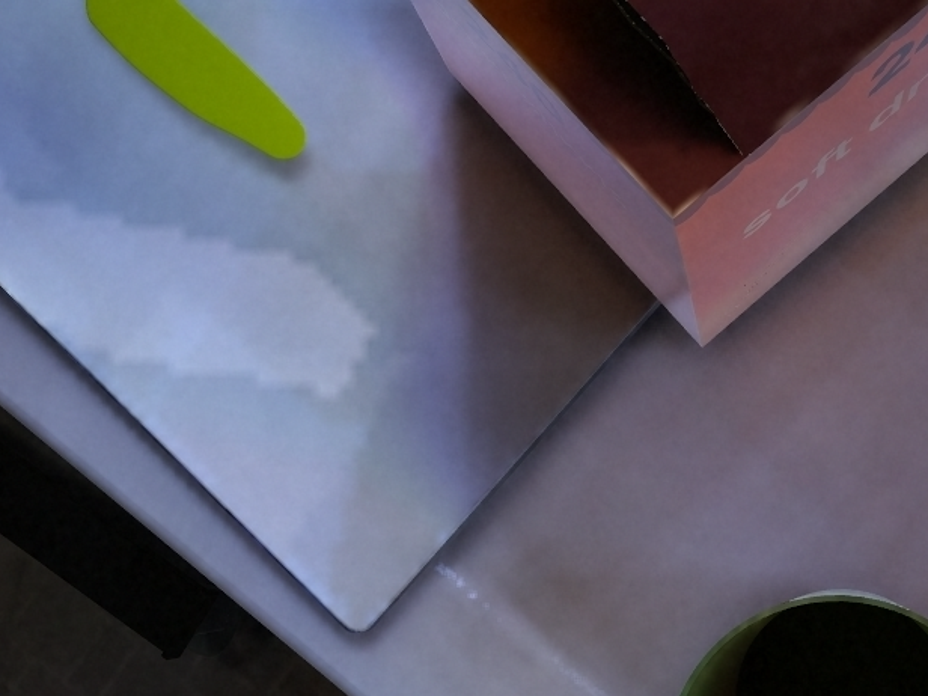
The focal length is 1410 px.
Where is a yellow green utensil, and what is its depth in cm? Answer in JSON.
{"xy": [198, 61], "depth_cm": 39.9}
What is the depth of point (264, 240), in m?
0.398
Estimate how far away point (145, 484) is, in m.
0.405
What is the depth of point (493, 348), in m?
0.388
